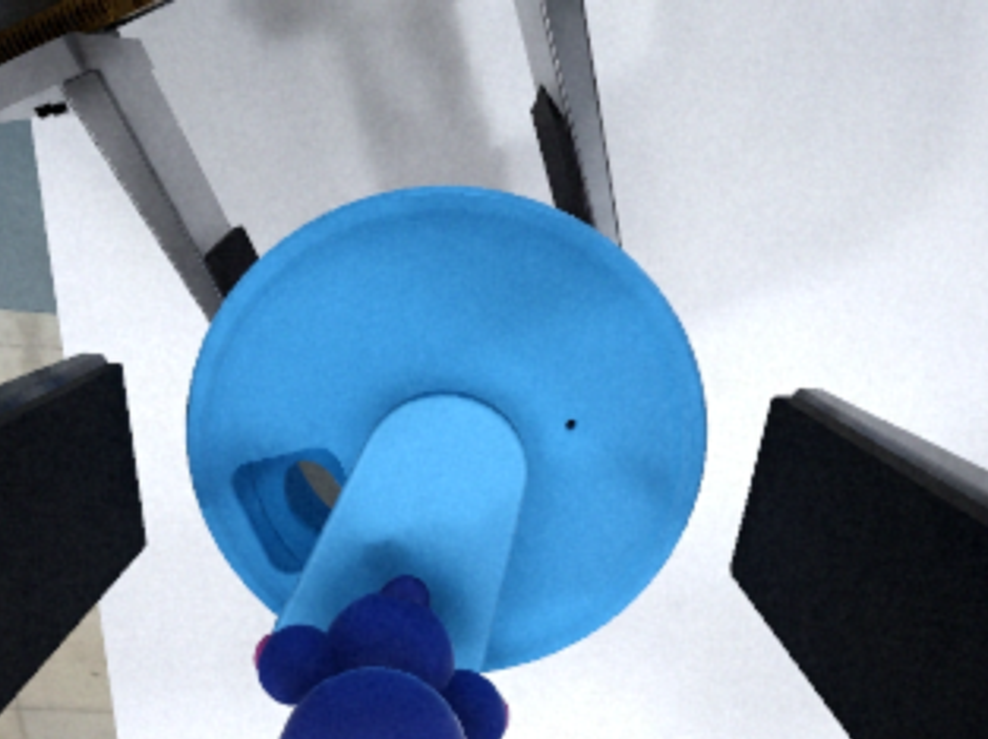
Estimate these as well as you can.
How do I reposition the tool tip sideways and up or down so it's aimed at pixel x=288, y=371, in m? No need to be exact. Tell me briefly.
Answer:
Slide 0.02 m to the left and 0.01 m up.
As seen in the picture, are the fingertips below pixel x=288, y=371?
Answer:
Yes.
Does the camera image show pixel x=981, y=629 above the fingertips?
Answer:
No.
